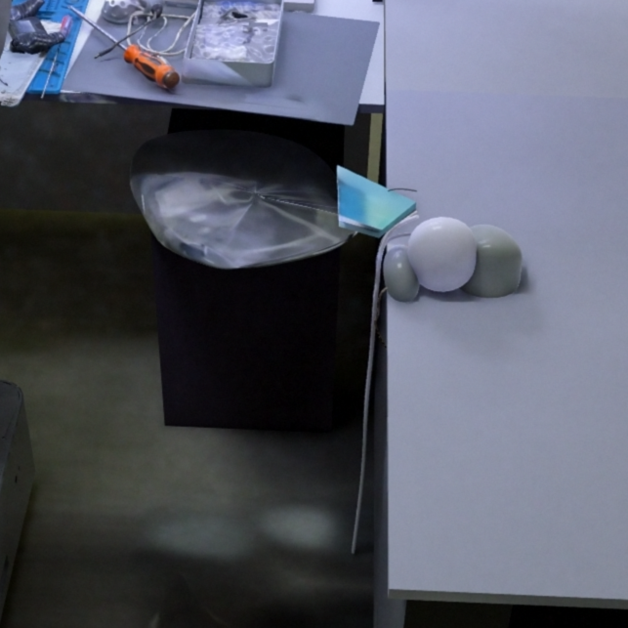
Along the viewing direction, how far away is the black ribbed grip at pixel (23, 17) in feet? ~7.8 ft.
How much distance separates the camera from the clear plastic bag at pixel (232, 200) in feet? ~7.8 ft.
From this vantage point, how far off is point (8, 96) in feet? ~7.3 ft.
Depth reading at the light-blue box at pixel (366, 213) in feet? ~6.5 ft.
